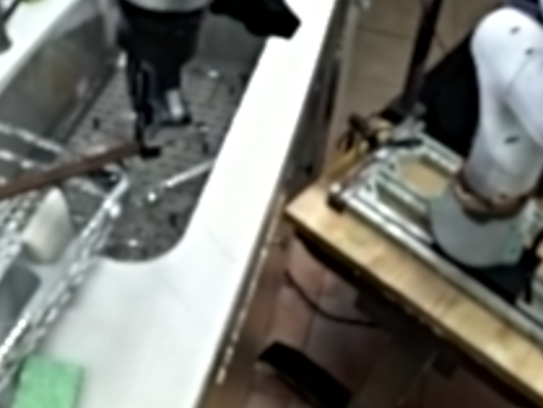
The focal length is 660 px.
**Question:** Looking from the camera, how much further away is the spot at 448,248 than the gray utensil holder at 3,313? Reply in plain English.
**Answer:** It's 37.6 centimeters deeper.

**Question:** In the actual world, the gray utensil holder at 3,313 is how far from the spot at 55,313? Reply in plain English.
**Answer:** Straight line: 7.3 centimeters.

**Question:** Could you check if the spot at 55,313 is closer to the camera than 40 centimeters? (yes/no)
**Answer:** no

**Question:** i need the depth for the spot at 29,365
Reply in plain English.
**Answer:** I'd say 69.9 centimeters.

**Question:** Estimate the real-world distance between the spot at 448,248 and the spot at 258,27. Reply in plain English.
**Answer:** Around 67.6 centimeters, point to point.

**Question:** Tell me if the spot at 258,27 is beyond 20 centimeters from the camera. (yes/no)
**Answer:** yes

